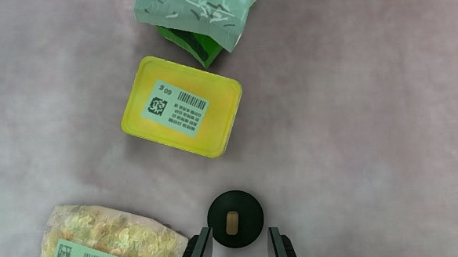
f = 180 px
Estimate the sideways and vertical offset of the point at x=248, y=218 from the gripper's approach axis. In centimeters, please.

right 0.8 cm, then down 1.4 cm

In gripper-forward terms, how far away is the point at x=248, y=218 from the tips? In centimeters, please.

5.4 cm

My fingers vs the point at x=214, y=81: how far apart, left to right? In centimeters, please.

left 2.2 cm

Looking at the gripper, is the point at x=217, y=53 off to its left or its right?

left

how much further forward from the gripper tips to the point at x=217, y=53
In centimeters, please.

10.0 cm

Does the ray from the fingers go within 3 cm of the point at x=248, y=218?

yes

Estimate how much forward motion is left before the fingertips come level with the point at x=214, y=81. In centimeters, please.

4.2 cm

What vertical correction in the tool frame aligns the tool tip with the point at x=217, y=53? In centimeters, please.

up 16.1 cm

